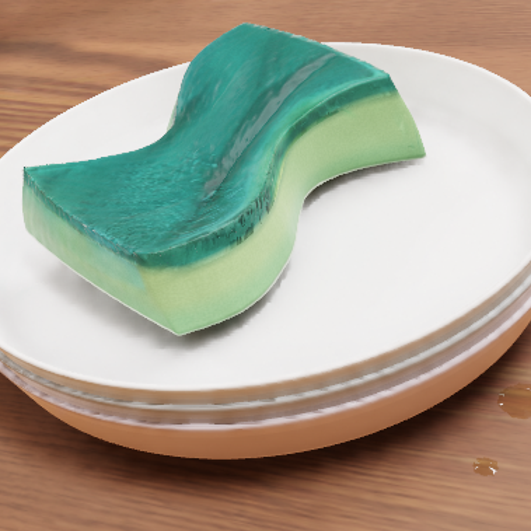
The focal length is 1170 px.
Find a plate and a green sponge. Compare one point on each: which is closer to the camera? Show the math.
Plate: pixel (346, 429), depth ≈ 28.6 cm
Green sponge: pixel (265, 138), depth ≈ 34.9 cm
Compare the depths: 28.6 < 34.9
Answer: plate
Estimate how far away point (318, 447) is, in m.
0.292
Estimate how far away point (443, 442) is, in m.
0.296
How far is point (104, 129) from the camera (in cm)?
42.6
